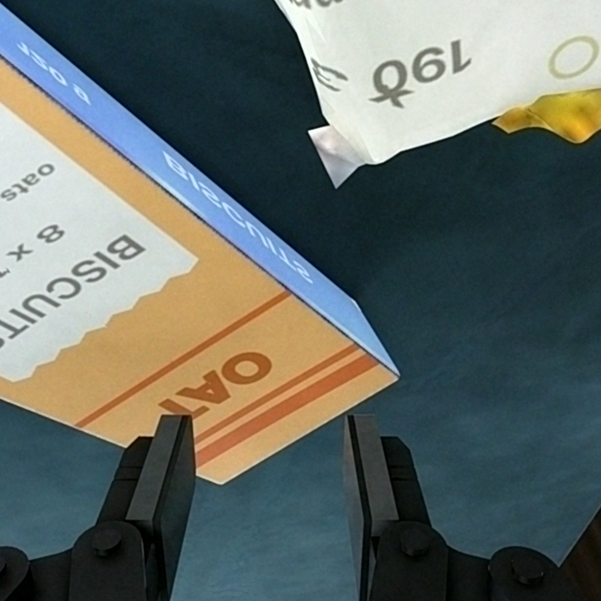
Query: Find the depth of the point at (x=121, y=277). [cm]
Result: 18.2
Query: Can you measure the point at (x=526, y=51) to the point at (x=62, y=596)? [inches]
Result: 5.3
